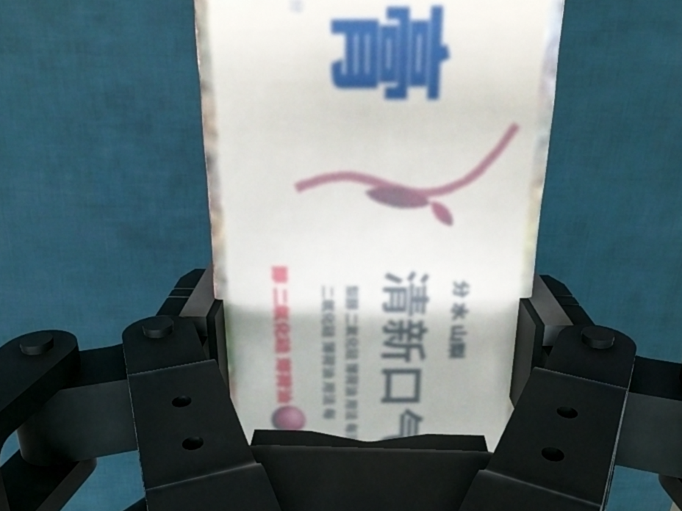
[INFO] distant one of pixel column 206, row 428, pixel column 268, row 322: pixel column 268, row 322
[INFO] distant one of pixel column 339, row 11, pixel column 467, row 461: pixel column 339, row 11
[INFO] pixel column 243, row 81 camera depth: 4.5 inches
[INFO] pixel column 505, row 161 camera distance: 4.7 inches
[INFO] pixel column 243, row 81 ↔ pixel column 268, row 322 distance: 1.8 inches
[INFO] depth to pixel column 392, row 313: 5.1 inches
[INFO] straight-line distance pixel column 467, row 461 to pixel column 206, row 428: 1.3 inches
